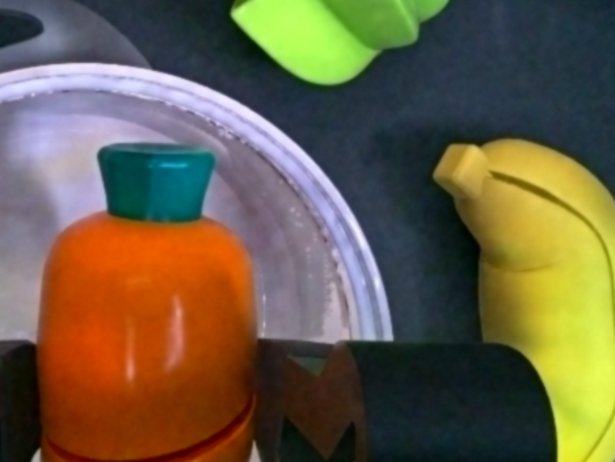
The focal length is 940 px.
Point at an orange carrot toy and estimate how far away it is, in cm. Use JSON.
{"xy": [160, 358], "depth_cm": 14.1}
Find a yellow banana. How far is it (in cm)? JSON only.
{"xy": [533, 290], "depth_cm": 21.1}
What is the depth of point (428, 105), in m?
0.24
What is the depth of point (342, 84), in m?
0.23
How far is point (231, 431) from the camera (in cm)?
15.2
